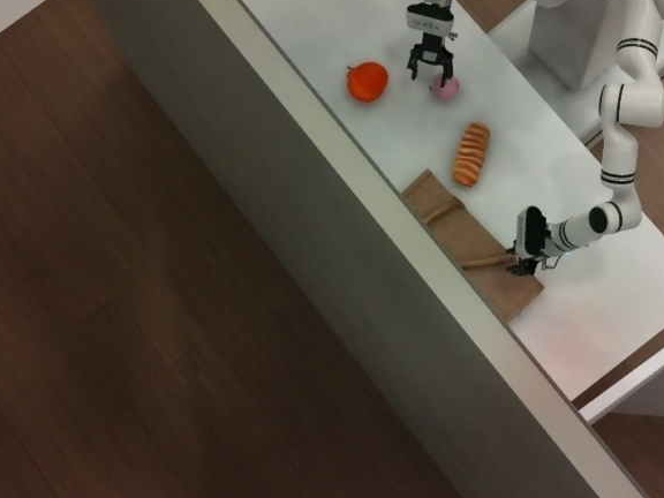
> What is the Euclidean distance between the red round fruit at pixel [368, 77] and point [223, 300], in m? Tell me briefly.
I'd say 0.98 m.
> Estimate depth: point [228, 334]. Report lengths in m. Tell me briefly.
Around 3.34 m.
> How far away does point [223, 300] sit from the point where this was shot, in m? Tell me briefly.
I'd say 3.37 m.
> How far back from the lens is the red round fruit at pixel [368, 77], in m? Tell me briefly.
Somewhere near 2.65 m.
> How far away does the striped bread at pixel [469, 156] sit from the point where this was shot, in m? Tell me briefly.
Depth: 2.60 m.
> How much distance separates the camera from point [82, 472], in m? Tell me briefly.
3.28 m or so.
> Is point [173, 247] less than 2 m from the camera? Return a boolean.
False
> How far does point [180, 142] lie from the point of view of this shot, in m? Tell me briefly.
Looks like 3.50 m.
